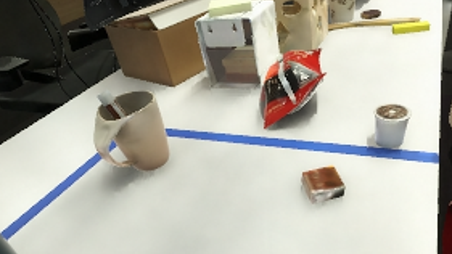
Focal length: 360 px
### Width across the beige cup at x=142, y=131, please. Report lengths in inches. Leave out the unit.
3.7

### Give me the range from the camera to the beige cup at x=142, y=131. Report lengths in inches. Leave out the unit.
19.0

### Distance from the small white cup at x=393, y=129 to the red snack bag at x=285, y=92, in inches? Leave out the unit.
7.0

